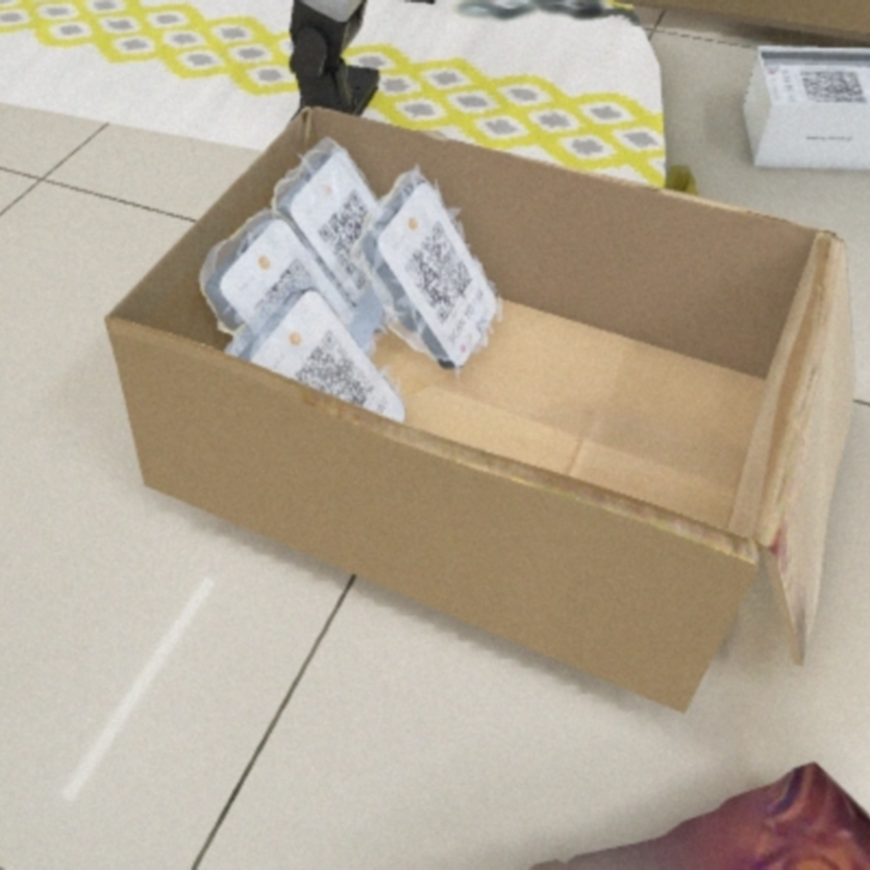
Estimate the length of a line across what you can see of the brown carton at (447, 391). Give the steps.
Actual size ~ 52.0 cm
Edges: (115, 305), (832, 491)
Size in the image = sqrt((832 - 115)**2 + (491 - 305)**2) = 741 px
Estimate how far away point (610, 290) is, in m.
0.72
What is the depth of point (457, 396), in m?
0.71
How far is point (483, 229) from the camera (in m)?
0.73
